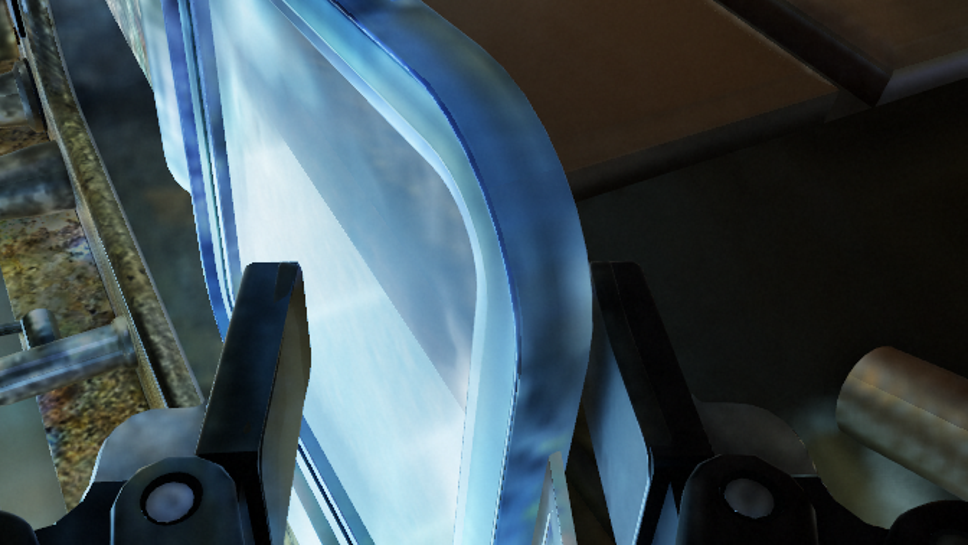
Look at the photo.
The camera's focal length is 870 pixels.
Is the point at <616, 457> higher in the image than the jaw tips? No.
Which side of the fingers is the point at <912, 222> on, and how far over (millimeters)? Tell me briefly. 146 mm to the right.
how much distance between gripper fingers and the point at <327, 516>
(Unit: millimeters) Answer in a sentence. It measures 137 mm.
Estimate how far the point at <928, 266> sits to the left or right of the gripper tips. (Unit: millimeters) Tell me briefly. Looks like 144 mm to the right.
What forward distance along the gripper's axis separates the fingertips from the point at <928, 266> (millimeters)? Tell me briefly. The point at <928, 266>: 102 mm.
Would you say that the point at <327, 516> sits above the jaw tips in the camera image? No.
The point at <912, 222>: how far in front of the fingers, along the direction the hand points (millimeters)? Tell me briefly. Roughly 118 mm ahead of the tips.
